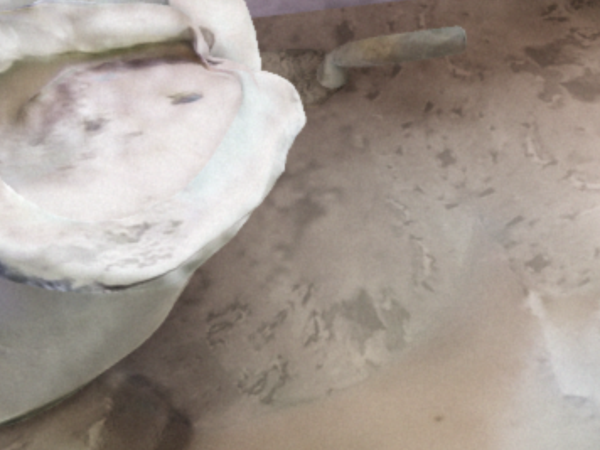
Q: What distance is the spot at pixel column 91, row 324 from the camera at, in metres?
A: Roughly 0.647 meters.
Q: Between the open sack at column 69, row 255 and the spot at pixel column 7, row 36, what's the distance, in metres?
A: Roughly 0.234 meters.
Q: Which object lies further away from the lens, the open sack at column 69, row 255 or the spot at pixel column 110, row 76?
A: The spot at pixel column 110, row 76.
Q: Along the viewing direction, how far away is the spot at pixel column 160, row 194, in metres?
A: Roughly 0.632 meters.
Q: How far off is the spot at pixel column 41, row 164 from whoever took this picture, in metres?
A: Roughly 0.677 meters.
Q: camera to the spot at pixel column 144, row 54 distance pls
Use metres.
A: Roughly 0.747 meters.
